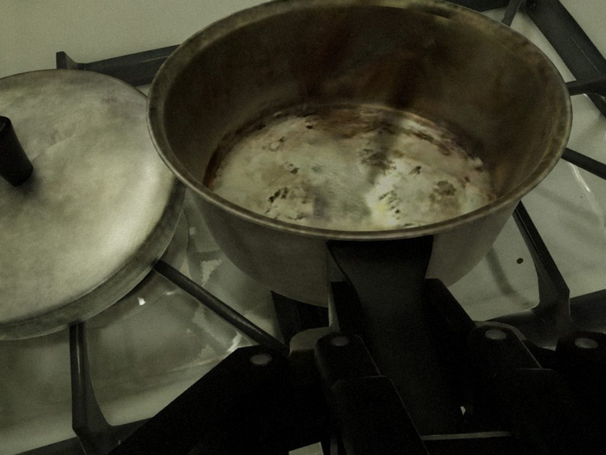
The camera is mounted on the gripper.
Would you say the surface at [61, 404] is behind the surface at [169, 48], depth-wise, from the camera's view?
No.
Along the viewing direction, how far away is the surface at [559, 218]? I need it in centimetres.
33.6
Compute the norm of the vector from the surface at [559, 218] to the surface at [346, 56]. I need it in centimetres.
16.7
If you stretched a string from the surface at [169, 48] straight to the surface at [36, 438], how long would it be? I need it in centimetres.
25.4
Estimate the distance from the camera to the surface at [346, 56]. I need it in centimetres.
28.6
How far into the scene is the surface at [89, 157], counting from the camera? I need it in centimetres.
27.1
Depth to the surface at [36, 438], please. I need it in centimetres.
26.7
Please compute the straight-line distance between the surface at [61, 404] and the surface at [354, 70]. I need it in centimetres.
23.6
